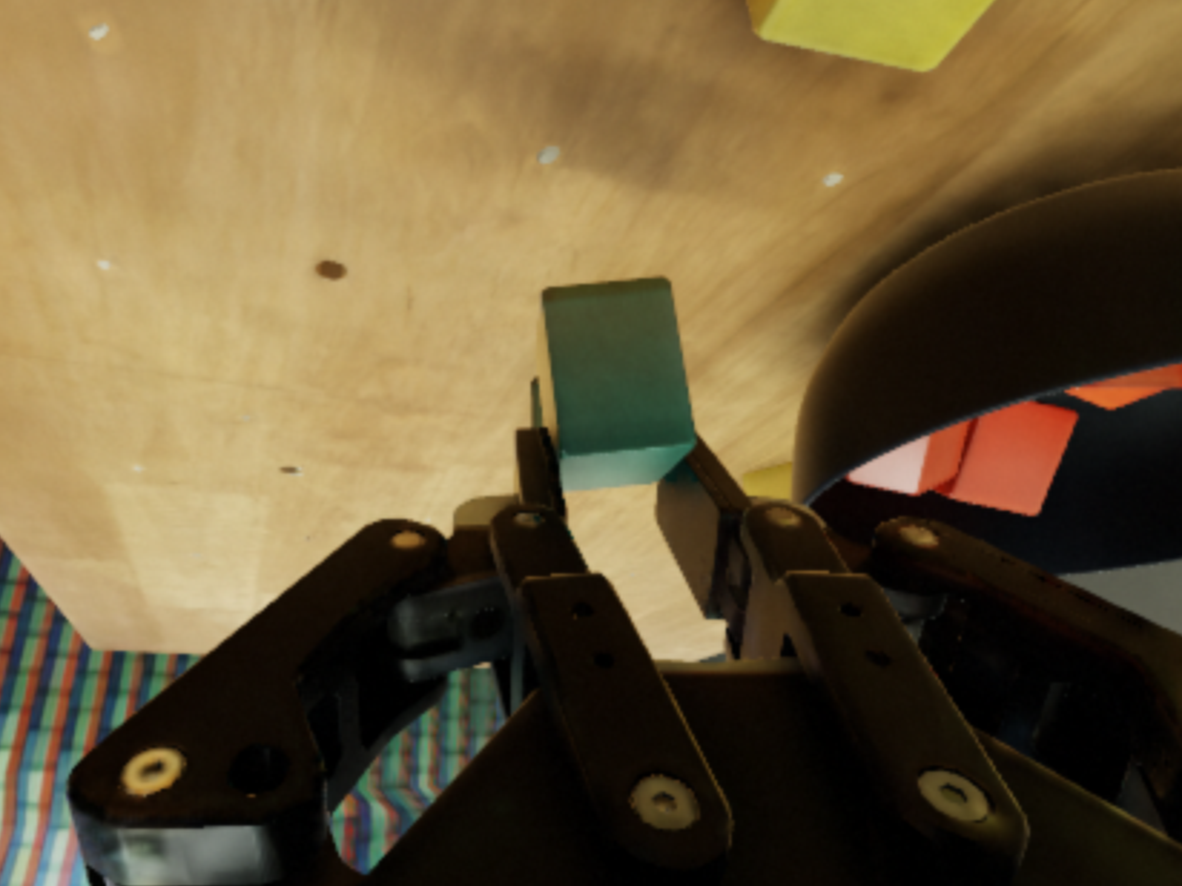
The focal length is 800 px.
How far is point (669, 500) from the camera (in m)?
0.16
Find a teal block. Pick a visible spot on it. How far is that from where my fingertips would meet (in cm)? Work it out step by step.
Where the fingertips would meet: at (604, 473), depth ≈ 16.9 cm
Teal block: at (618, 388), depth ≈ 14.3 cm
Ahead = object depth - fingertip depth = 14.3 - 16.9 = -2.6 cm
Right of the fingertips ≈ -0.1 cm
Down from the fingertips ≈ -1.7 cm
Straight-line distance = √(ahead² + right² + down²) = √((-2.6)² + (-0.1)² + (-1.7)²) = 3.1 cm
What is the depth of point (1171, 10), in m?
0.16
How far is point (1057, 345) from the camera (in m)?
0.16
